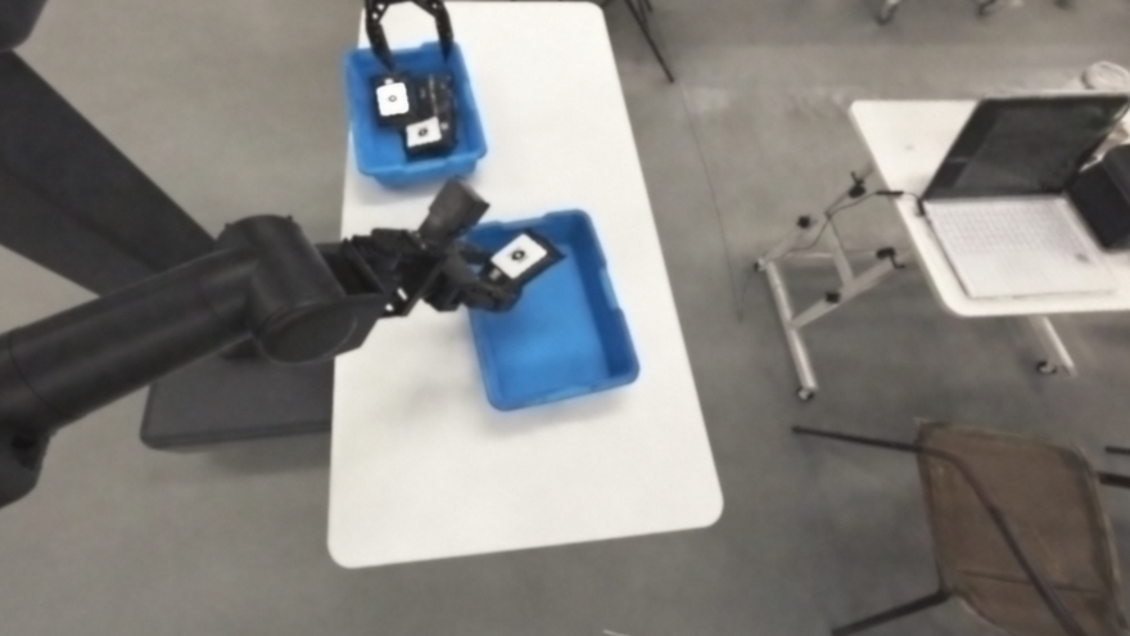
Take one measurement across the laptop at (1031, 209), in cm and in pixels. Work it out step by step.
Real size ~ 41.3 cm
Opposite edges: (1031, 89), (1031, 296)
Size in the image = 296 - 89 = 207 px
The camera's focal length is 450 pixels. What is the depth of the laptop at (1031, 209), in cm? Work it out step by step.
Distance = focal length * real size / size in the image = 450 * 41.3 / 207 = 89.8 cm
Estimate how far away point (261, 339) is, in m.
0.338
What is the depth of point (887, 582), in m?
1.343
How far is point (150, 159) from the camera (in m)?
1.771
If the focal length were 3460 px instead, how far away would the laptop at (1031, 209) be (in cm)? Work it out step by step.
Distance = focal length * real size / size in the image = 3460 * 41.3 / 207 = 690.3 cm
